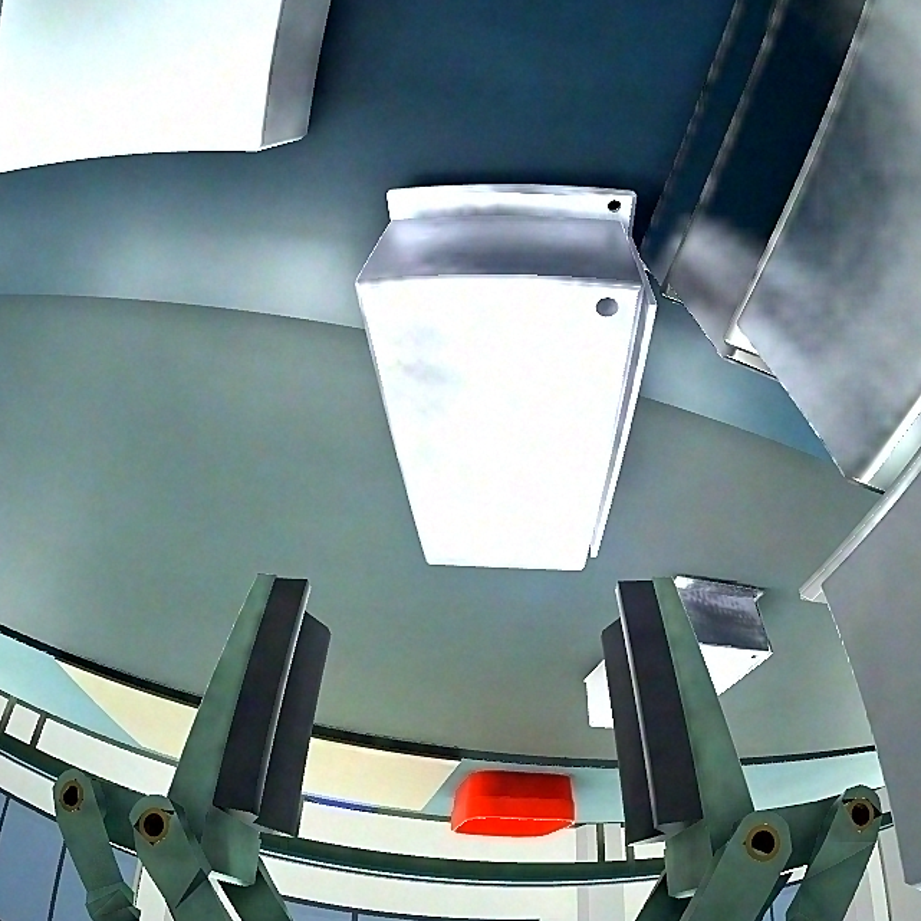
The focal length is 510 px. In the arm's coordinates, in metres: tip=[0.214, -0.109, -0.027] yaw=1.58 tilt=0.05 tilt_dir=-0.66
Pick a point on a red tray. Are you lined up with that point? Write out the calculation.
Red tray: at (482, 811)
Spot straight below the gripper: (469, 501)
Gap right in the image ~ -0.002 m
Gap up in the image ~ -0.360 m
Image right, in the arm's axes = (cos(yaw), sin(yaw)) = (cos(1.58), sin(1.58)) = (-0.009, 1.000)
Image up, in the arm's axes = (-sin(yaw), cos(yaw)) = (-1.000, -0.009)
Move = gap right * image right + gap up * image up = -0.002 * (-0.009, 1.000) + (-0.360) * (-1.000, -0.009) = (0.360, 0.001) m
Goal = tip + move = (0.214, -0.109) + (0.360, 0.001) = (0.574, -0.108) m
Distance to move = sqrt(0.360**2 + 0.001**2) = 0.360 m
Lined up (within 0.02 m)? 0.360 >= 0.02, so no
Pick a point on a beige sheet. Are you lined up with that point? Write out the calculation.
Beige sheet: at (349, 775)
Spot straight below the gripper: (469, 501)
Gap right in the image ~ -0.136 m
Gap up in the image ~ -0.408 m
Image right, in the arm's axes = (cos(yaw), sin(yaw)) = (cos(1.58), sin(1.58)) = (-0.009, 1.000)
Image up, in the arm's axes = (-sin(yaw), cos(yaw)) = (-1.000, -0.009)
Move = gap right * image right + gap up * image up = -0.136 * (-0.009, 1.000) + (-0.408) * (-1.000, -0.009) = (0.409, -0.132) m
Goal = tip + move = (0.214, -0.109) + (0.409, -0.132) = (0.623, -0.241) m
Distance to move = sqrt(0.409**2 + (-0.132)**2) = 0.430 m
Lined up (within 0.02 m)? 0.430 >= 0.02, so no
